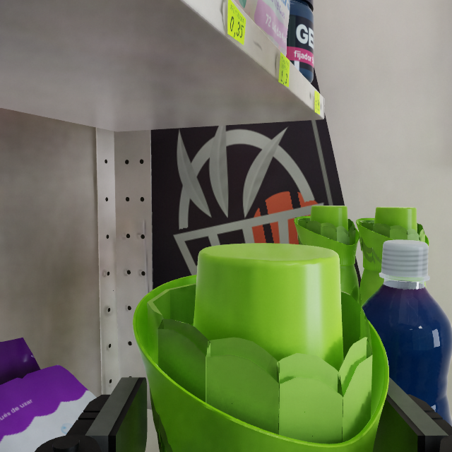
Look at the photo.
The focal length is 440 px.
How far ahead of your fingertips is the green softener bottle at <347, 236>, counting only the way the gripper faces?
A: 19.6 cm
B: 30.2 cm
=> B
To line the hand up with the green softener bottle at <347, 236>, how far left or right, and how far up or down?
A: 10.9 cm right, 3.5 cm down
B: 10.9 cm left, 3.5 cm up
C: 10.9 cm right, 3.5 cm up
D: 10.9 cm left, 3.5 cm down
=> C
